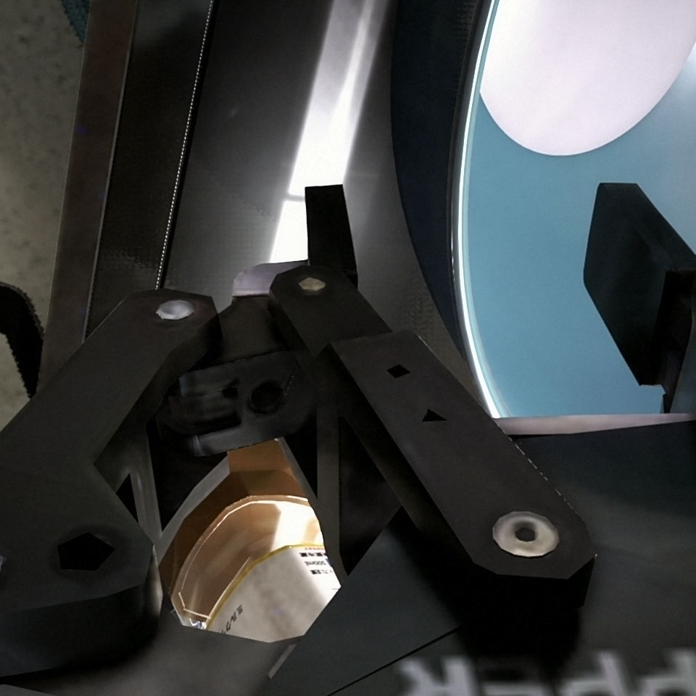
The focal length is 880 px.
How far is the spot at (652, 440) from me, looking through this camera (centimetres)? Approx. 9.9 cm
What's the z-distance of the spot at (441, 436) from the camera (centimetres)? Approx. 8.7 cm
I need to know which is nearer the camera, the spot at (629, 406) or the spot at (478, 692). The spot at (478, 692)
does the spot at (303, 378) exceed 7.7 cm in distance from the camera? Yes
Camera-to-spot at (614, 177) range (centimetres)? Approx. 37.6 cm
